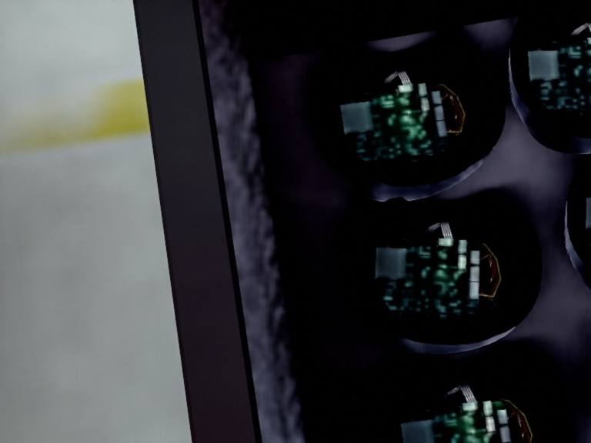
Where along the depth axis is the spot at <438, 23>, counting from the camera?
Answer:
around 1.135 meters
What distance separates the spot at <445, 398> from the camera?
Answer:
around 1.049 meters
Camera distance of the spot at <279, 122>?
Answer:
around 1.125 meters
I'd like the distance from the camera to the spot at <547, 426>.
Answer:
around 1.043 meters
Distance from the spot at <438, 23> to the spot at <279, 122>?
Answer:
around 0.096 meters
